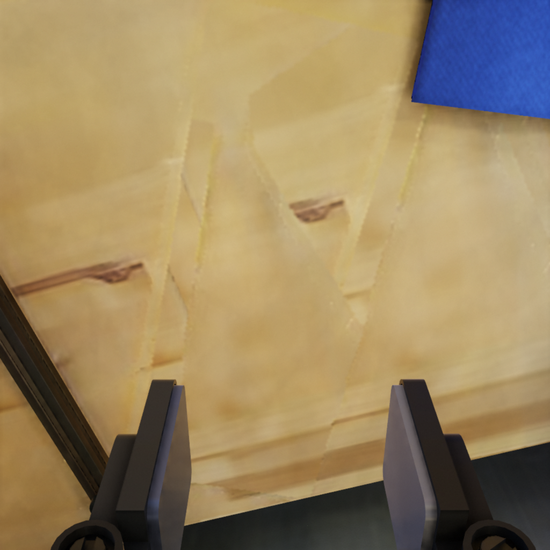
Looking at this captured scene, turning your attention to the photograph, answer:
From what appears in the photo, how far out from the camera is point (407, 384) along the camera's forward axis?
0.463 ft

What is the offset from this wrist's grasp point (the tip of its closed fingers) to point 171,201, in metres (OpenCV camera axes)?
(-0.067, -0.081, 0.237)

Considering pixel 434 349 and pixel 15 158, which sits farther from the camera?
pixel 434 349

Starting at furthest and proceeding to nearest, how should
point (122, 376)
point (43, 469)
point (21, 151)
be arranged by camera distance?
1. point (43, 469)
2. point (122, 376)
3. point (21, 151)

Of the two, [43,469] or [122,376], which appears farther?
[43,469]

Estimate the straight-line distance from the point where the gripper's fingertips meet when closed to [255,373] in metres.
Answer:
0.301

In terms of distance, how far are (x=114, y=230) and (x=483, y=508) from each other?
1.055 feet

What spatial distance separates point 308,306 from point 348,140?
0.382ft

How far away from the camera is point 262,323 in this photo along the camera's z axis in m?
0.434

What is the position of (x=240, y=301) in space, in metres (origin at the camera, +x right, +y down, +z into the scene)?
(-0.023, 0.018, 0.425)

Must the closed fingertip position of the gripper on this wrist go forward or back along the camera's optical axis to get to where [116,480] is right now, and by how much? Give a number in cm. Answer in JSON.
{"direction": "back", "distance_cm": 2.8}

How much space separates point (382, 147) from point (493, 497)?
1.644 feet

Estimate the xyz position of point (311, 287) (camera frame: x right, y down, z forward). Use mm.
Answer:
(25, 8, 421)

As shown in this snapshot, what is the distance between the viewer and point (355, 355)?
448 millimetres

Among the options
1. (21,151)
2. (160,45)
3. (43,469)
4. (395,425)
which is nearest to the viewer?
(395,425)

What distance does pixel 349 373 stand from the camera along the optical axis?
1.492ft

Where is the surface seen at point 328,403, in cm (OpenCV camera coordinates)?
(4.0, 9.5, 46.7)

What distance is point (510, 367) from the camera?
17.90 inches

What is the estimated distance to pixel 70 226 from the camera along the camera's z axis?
0.398 meters

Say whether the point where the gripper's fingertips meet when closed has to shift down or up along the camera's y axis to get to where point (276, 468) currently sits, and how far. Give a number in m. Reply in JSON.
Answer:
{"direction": "down", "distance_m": 0.117}

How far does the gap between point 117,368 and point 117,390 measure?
0.78 inches

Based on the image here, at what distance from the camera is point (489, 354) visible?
449 mm

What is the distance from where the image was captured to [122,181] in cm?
38.4

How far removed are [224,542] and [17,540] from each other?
295 millimetres

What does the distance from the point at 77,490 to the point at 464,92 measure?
1.346ft

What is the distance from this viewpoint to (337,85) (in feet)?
1.181

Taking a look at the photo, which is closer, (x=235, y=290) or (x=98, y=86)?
(x=98, y=86)
